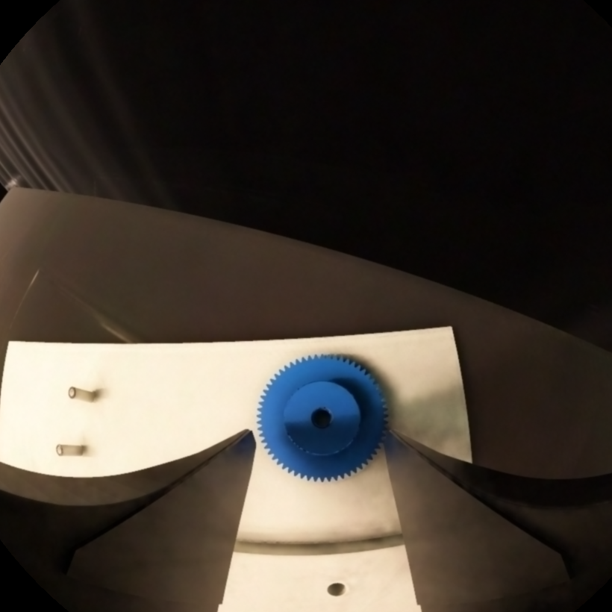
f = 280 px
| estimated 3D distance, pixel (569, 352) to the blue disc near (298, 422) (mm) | 199 |
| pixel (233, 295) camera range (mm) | 168 |
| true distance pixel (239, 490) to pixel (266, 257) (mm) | 137 |
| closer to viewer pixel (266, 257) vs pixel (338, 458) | pixel (338, 458) |
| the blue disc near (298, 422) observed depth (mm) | 110 |
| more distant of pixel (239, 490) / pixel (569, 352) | pixel (569, 352) |
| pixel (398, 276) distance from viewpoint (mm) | 167 |
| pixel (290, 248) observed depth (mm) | 180 |
